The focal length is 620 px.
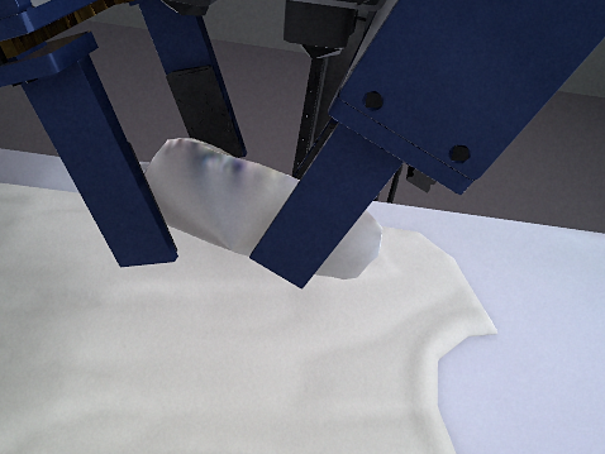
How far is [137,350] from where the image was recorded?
0.41 m

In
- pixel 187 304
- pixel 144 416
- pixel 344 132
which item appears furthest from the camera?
pixel 187 304

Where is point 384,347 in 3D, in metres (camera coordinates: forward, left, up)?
(0.444, -0.057, -0.084)

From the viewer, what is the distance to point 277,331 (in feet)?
1.44

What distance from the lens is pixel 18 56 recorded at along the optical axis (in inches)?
7.41

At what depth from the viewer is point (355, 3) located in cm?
20.7

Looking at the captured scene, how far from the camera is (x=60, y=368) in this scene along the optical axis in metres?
0.38

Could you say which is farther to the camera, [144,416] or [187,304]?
[187,304]

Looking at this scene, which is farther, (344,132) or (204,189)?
(204,189)

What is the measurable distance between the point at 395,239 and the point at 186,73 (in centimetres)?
30.1

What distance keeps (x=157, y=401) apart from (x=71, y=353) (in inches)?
2.63

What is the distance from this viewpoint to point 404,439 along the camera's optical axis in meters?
0.39

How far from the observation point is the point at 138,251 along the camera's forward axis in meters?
0.25

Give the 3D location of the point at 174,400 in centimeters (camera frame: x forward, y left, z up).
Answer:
(38.1, 7.8, -10.4)

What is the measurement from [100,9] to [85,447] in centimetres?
23.8

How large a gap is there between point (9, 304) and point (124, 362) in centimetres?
9.5

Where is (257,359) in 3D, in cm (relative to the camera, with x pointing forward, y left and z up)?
(41.7, 3.0, -8.7)

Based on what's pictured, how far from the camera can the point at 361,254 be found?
261 millimetres

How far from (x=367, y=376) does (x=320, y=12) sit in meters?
0.27

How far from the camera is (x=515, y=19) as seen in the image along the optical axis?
0.458ft

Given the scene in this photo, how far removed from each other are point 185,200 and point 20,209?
29.5 centimetres

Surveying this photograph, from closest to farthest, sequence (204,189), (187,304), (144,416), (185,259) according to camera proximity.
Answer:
(204,189) → (144,416) → (187,304) → (185,259)
